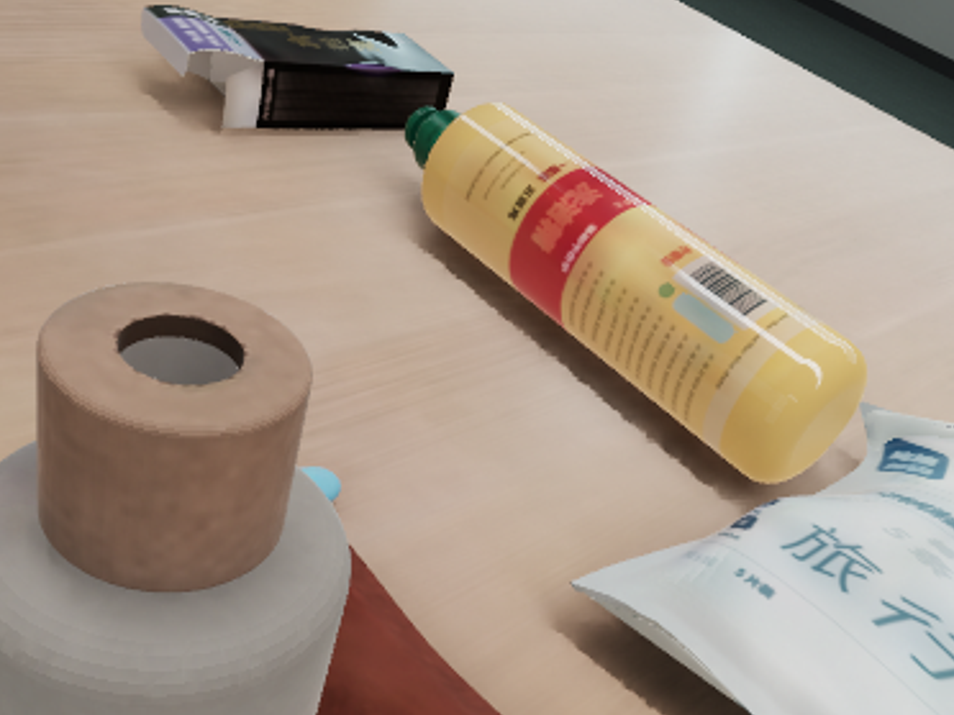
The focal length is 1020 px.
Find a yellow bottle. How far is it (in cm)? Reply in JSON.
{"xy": [688, 331], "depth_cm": 35.6}
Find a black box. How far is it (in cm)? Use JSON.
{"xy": [280, 65], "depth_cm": 46.7}
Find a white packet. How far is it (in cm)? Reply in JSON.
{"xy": [929, 670], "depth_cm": 27.6}
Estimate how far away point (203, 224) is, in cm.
40.0
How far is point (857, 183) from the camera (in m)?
0.71
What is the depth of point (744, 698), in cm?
26.0
